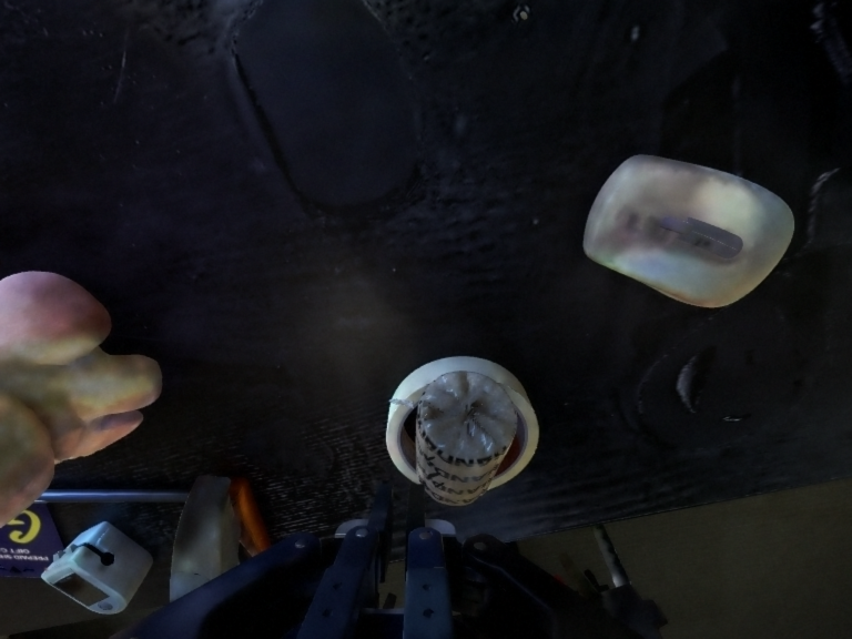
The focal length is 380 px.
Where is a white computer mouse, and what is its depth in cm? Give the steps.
Location: (749, 227)
Endpoints: (601, 187), (773, 269)
Apparent span = √((773 - 601)² + (269 - 187)²) = 191 px
Actual span ≈ 9.3 cm
Distance = focal length × actual span / apparent span = 380 × 9.3 / 191 = 18.5 cm
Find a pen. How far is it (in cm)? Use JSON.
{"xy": [130, 494], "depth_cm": 27.4}
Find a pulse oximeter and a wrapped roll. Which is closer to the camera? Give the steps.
Pulse oximeter: pixel (102, 548), depth ≈ 28.2 cm
Wrapped roll: pixel (479, 439), depth ≈ 17.7 cm
Comparison: 17.7 < 28.2
Answer: wrapped roll
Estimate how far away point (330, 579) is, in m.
0.10
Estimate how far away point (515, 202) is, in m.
0.20
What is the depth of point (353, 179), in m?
0.19
